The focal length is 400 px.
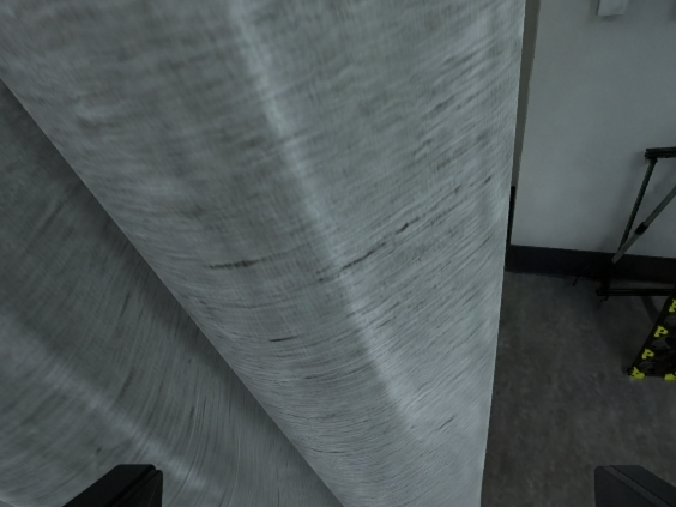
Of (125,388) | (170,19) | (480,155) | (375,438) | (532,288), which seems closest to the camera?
(170,19)

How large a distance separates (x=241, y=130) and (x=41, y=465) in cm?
12.0

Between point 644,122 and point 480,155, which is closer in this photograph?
point 480,155

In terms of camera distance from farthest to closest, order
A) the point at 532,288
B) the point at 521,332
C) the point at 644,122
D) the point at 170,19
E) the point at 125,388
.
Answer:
the point at 532,288 → the point at 521,332 → the point at 644,122 → the point at 125,388 → the point at 170,19

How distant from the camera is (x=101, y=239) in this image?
15.2 centimetres

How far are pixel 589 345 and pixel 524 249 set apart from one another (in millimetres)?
414

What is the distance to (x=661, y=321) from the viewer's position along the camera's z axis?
3.590ft

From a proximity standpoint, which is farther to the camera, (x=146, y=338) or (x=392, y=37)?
(x=146, y=338)

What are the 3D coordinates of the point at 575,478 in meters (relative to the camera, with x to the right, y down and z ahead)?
(0.682, 0.642, 1.127)

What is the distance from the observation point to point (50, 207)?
0.13m

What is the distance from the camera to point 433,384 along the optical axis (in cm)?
20.5

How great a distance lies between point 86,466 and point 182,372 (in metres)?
0.05

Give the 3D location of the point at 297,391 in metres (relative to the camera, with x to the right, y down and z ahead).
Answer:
(-0.015, 0.056, 0.166)

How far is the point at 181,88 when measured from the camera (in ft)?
0.24

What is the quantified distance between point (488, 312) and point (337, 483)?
0.16 m

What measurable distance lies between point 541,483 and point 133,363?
1.34 metres

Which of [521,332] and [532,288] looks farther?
[532,288]

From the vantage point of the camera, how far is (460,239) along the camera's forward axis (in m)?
0.15

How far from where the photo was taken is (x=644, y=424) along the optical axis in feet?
3.87

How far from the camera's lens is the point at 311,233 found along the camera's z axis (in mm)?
106

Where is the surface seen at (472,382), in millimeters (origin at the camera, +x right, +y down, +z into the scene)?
(82, 77, 239)

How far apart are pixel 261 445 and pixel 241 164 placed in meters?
0.23

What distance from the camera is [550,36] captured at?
1.04 meters
